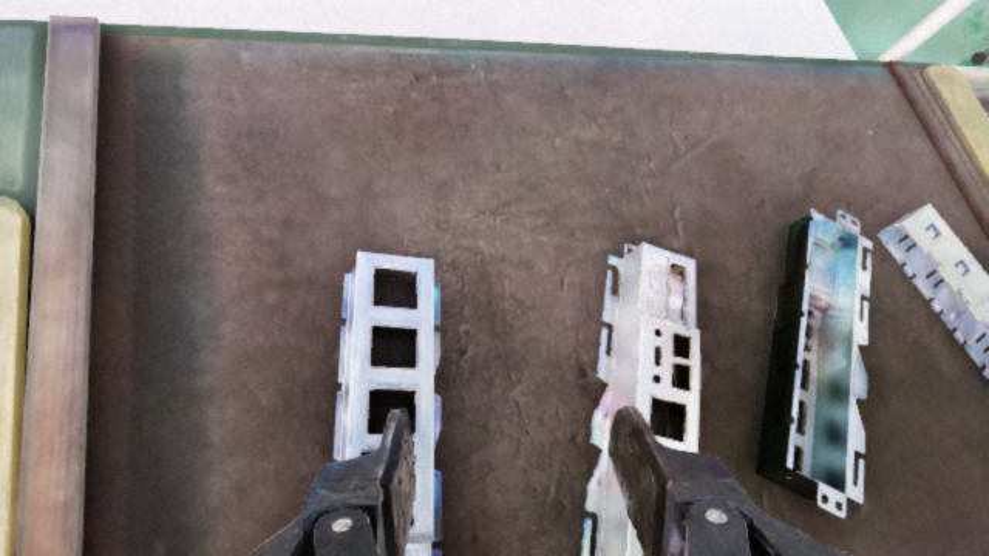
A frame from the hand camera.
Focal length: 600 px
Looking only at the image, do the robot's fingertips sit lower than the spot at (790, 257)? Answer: Yes
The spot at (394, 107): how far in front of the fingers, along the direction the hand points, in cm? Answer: 11.7 cm
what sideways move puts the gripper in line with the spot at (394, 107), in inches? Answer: Left: 1.7 in
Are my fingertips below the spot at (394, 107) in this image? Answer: Yes
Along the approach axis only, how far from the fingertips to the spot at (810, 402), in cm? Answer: 8.6 cm
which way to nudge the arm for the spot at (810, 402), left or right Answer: Right
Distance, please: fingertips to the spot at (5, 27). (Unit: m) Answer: 0.227 m
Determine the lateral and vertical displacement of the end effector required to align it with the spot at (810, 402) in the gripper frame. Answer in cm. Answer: Right: 13.7 cm, then down: 3.8 cm
